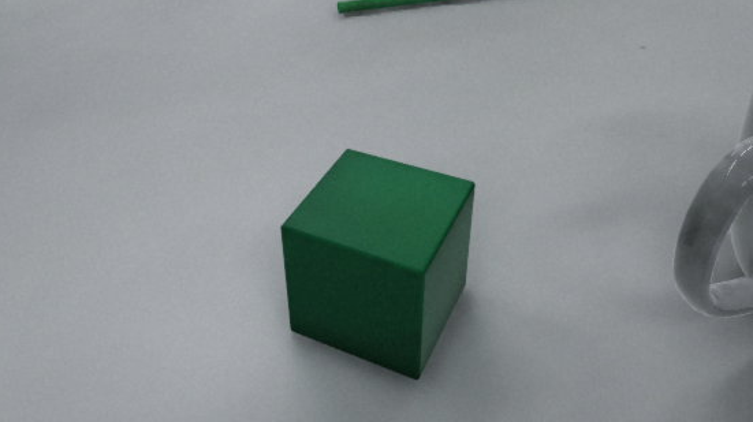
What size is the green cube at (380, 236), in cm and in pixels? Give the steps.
Actual size ≈ 6.8 cm
Endpoints: (336, 349), (408, 165)
Apparent size = √((408 - 336)² + (349 - 165)²) = 198 px
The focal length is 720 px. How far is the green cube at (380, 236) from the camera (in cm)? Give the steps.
Depth = focal length · actual size / apparent size = 720 · 6.8 / 198 = 24.7 cm
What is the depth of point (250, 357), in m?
0.25
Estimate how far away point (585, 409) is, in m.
0.23
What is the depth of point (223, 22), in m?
0.48
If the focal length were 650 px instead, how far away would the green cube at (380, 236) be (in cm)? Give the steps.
Depth = focal length · actual size / apparent size = 650 · 6.8 / 198 = 22.3 cm
